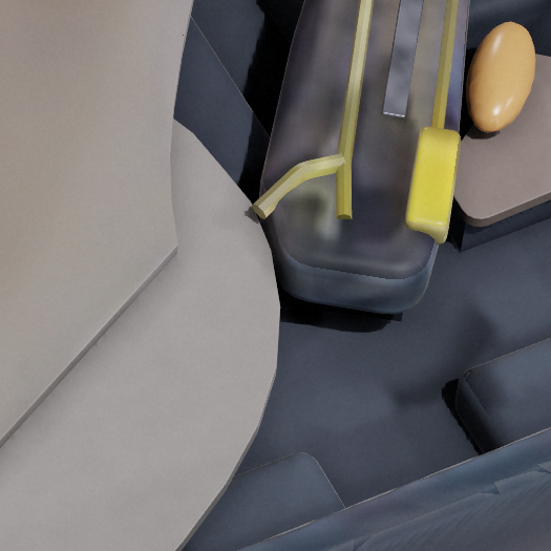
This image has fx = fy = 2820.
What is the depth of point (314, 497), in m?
0.542
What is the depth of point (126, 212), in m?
0.562
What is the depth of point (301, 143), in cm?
57.3
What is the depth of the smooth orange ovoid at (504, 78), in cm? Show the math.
True size: about 1.4 cm
Edge pixels: (469, 67), (531, 87)
Size in pixels = sqrt((531 - 469)^2 + (87 - 67)^2) = 65 px
Depth = focal length * true size / size in pixels = 2820 * 1.4 / 65 = 60.7 cm
